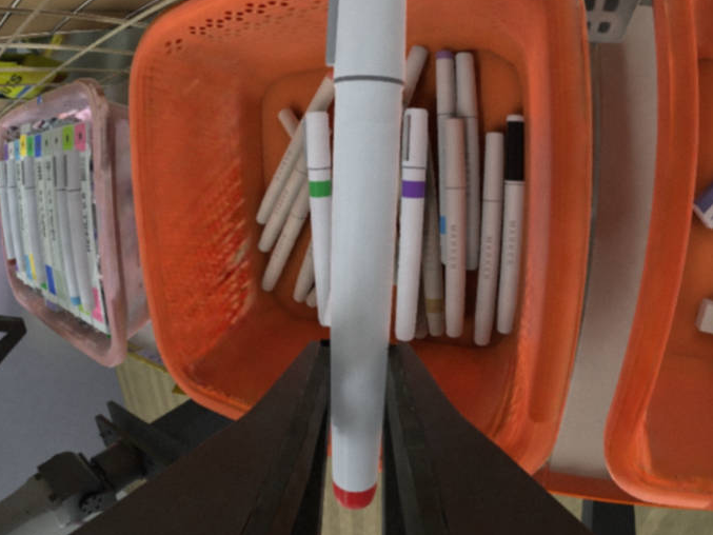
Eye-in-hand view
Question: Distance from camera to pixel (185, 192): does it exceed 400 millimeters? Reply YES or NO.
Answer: NO

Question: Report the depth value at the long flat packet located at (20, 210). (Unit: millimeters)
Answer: Somewhere near 387 millimeters.

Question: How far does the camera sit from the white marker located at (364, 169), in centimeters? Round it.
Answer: Approximately 7 centimeters.

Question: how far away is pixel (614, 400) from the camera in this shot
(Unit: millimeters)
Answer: It's 142 millimeters away.

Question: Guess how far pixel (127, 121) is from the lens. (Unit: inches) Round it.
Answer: About 12 inches.

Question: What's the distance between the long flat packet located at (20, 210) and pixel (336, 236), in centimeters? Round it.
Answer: About 51 centimeters apart.

